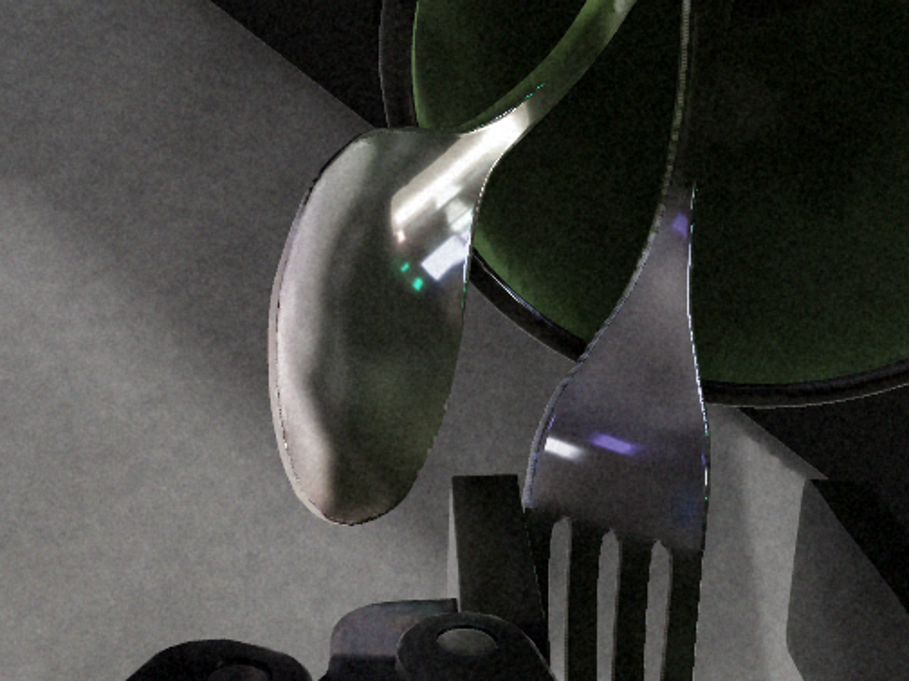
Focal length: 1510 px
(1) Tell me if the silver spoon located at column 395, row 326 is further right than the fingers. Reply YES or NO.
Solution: NO.
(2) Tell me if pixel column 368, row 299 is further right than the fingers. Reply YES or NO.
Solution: NO.
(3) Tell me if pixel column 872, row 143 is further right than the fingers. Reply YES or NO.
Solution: YES.
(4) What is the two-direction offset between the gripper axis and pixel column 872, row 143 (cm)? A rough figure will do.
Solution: 5 to the right; 3 up
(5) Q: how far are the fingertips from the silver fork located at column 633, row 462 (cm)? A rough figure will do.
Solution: 2
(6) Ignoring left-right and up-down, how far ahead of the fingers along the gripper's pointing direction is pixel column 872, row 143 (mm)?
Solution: 88
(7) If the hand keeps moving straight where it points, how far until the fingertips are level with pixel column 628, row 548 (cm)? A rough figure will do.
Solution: 1
